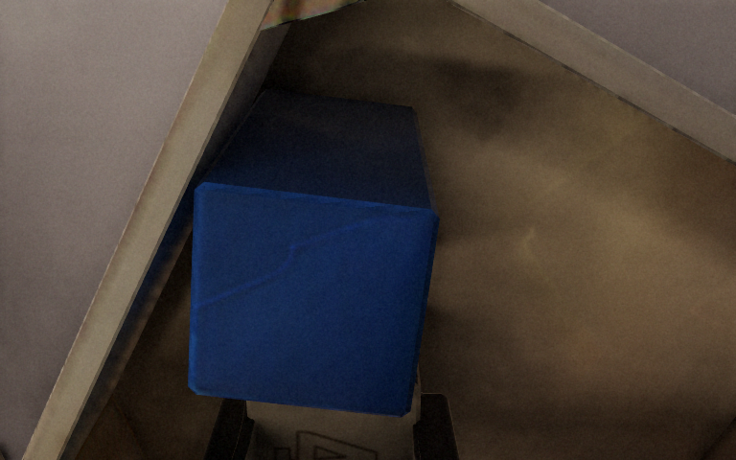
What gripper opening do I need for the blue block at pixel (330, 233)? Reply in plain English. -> Looks like 2.9 centimetres.
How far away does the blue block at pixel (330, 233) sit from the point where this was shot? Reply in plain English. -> Close to 9.3 centimetres.
